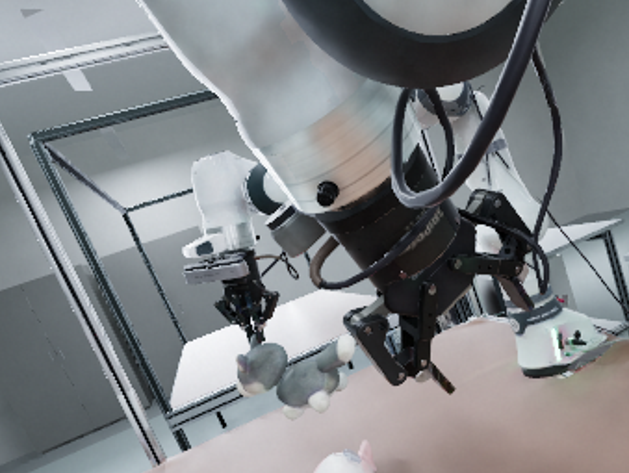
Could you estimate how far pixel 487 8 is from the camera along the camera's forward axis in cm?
15.9

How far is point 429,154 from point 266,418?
1.034m

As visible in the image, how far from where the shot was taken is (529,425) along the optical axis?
3.040ft

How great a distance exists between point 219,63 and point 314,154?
0.056 meters

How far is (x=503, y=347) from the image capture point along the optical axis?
1423 mm

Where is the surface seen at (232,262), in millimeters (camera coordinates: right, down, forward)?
(-134, 52, 965)

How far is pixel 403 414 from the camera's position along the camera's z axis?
4.072ft

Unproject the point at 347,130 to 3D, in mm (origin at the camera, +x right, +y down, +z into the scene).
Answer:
(19, -50, 272)

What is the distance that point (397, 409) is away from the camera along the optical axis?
4.240 feet

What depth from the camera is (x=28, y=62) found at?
163.6 cm

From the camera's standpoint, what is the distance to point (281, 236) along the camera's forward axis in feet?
1.280

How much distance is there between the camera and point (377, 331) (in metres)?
0.338

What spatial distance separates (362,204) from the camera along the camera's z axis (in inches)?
11.89

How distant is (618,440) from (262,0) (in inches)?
33.30

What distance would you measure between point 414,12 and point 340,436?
4.080 feet

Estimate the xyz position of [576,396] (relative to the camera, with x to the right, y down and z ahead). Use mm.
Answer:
(534, 324, 964)

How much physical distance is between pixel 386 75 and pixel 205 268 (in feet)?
2.735

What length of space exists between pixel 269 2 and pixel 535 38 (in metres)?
0.159
